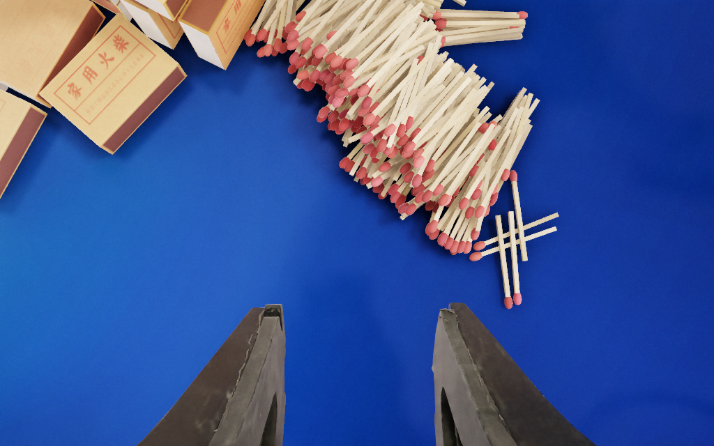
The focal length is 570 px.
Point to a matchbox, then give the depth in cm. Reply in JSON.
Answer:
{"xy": [139, 83], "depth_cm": 25.0}

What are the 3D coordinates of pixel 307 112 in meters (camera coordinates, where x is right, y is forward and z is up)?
(-0.023, 0.266, 0.051)

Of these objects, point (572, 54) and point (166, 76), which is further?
point (572, 54)

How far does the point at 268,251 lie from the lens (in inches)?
10.16

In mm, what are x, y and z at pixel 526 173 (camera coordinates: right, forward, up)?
(79, 266, 23)

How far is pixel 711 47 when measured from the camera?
27.7 cm

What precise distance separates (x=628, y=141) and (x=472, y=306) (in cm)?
10.8

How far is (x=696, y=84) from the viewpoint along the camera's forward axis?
0.275 meters

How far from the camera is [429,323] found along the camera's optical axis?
257 mm

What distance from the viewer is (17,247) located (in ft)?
0.834

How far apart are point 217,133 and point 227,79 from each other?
26 mm

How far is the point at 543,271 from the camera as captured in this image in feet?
0.857

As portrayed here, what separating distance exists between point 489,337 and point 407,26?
180 mm

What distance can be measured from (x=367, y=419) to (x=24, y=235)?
0.172 meters

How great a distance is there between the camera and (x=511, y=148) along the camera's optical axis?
25.3cm

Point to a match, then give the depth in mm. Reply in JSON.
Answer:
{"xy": [372, 116], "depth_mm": 230}

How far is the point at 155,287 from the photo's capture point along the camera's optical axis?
0.834ft

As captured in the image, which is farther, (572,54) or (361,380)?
(572,54)

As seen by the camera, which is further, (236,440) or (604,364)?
(604,364)
